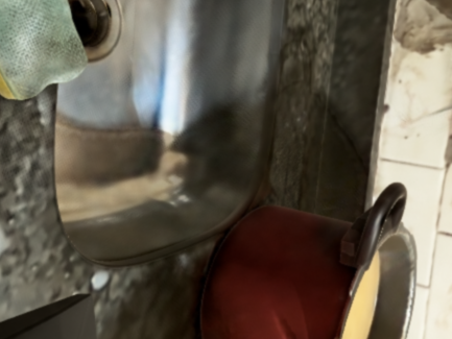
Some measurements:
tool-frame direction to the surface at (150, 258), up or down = down
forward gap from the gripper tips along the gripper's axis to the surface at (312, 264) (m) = 0.358
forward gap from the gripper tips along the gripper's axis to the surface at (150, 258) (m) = 0.352
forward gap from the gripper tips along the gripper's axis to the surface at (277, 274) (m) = 0.363
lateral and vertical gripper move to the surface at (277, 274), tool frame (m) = 0.019 to the right; 0.194 down
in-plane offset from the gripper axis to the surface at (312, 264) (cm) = 5.3 to the right; 17.9 down
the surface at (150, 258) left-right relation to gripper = left
